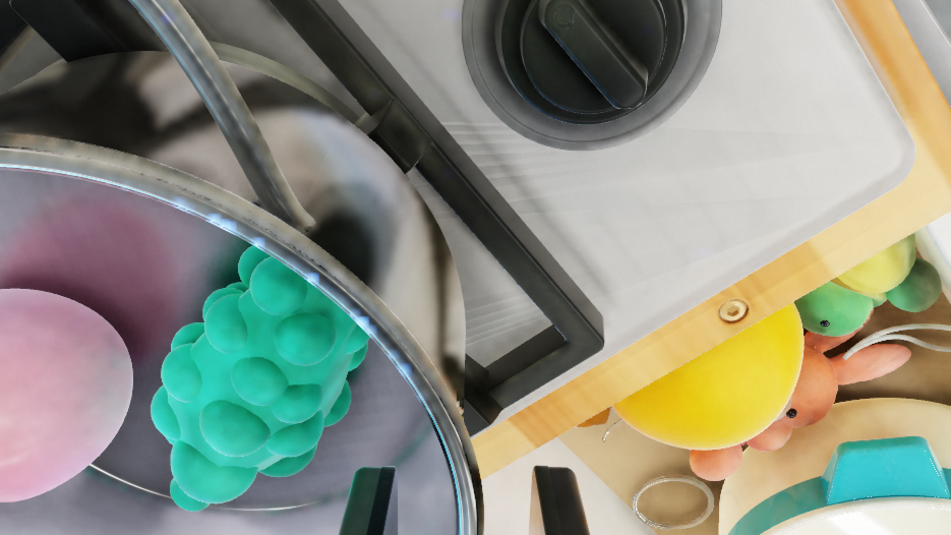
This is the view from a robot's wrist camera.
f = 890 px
nearer to end effector the thin ring vs the spot at pixel (816, 310): The spot at pixel (816, 310).
gripper advance to level with the spot at pixel (473, 370): 2.5 inches.
the spot at pixel (473, 370) horizontal offset from tool tip: 0.2 inches to the right.
